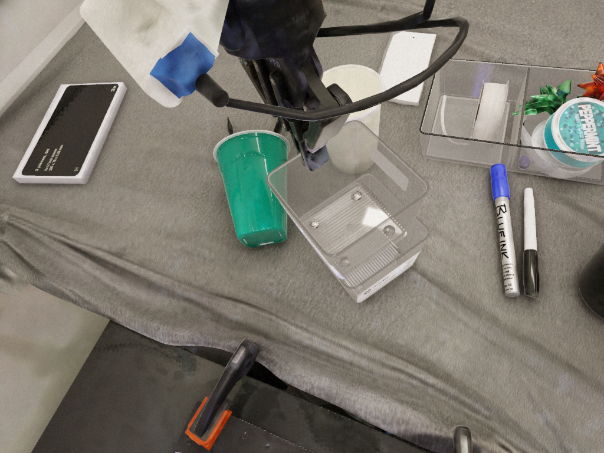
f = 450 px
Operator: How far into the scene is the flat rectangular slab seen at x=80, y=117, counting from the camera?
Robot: 712mm
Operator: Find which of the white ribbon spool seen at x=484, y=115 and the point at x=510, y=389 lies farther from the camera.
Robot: the white ribbon spool seen at x=484, y=115
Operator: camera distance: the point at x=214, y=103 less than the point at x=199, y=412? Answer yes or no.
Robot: yes
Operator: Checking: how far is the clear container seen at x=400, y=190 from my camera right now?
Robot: 392mm
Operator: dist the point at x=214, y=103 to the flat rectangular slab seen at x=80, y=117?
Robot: 614mm
